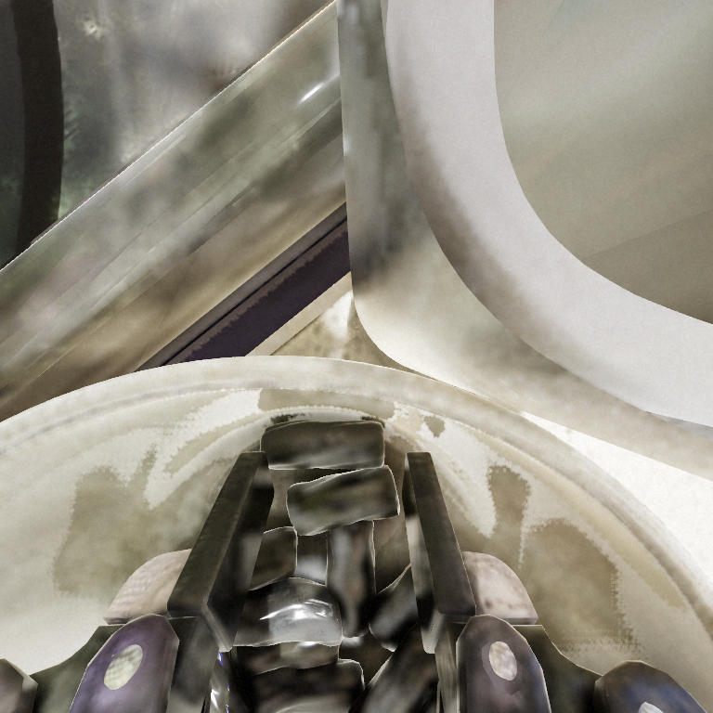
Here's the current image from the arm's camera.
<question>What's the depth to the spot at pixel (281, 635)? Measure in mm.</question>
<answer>94 millimeters</answer>
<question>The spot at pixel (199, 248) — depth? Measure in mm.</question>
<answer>64 millimeters</answer>
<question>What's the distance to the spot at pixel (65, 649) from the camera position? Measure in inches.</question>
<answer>3.0 inches</answer>
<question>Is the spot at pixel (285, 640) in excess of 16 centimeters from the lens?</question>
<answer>No</answer>
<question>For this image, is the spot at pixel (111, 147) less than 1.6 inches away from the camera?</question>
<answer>No</answer>
